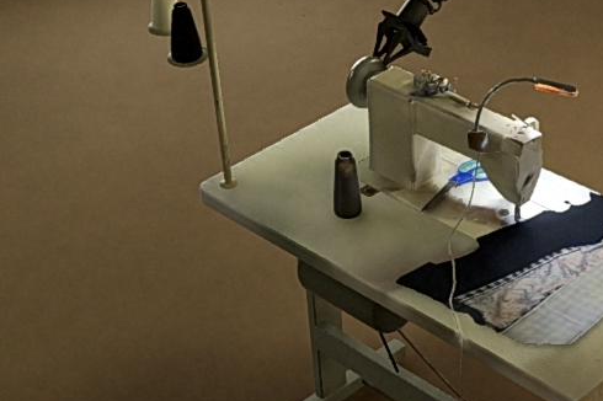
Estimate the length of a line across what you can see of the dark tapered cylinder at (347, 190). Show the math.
Real size ≈ 14.5 cm
Opposite edges: (347, 150), (347, 218)
Size in pixels = 218 - 150 = 68 px
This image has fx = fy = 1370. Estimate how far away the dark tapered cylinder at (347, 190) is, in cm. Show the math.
Distance = focal length · real size / size in pixels = 1370 · 14.5 / 68 = 292.1 cm
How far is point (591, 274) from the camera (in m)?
2.708
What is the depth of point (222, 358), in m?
3.766
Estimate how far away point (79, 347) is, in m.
3.826
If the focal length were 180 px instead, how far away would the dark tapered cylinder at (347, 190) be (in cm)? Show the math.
Distance = focal length · real size / size in pixels = 180 · 14.5 / 68 = 38.4 cm
